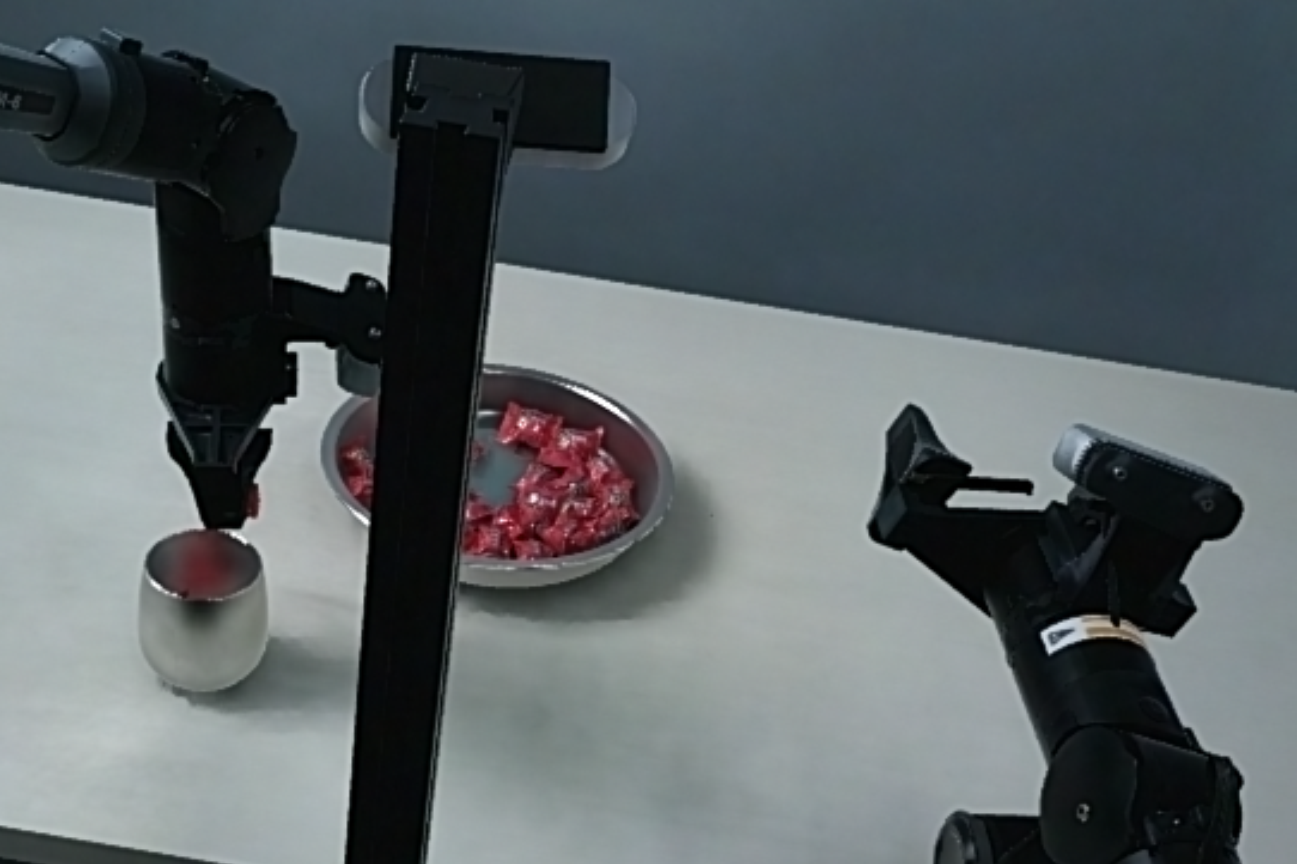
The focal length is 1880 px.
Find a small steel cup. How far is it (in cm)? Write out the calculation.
Position in the image: (175, 640)
Opposite edges: (138, 610), (267, 610)
Size in the image = 267 - 138 = 129 px
True size ≈ 7.1 cm
Distance = focal length × true size / size in the image = 1880 × 7.1 / 129 = 103.5 cm
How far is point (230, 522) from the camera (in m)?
1.039
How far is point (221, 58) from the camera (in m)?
1.746
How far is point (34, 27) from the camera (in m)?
1.750
